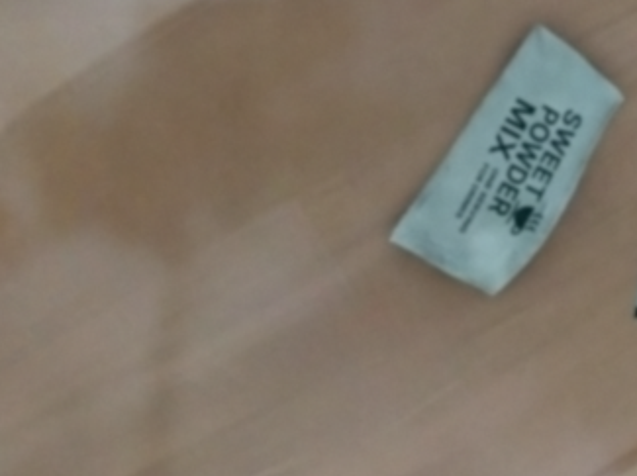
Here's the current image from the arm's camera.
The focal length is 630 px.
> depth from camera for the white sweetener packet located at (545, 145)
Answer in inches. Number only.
5.4
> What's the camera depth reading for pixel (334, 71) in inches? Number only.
5.1
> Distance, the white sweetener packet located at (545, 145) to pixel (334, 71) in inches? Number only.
2.0
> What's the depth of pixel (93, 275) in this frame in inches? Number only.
5.4
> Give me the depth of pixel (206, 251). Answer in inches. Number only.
5.5
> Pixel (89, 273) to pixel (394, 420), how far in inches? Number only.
3.5
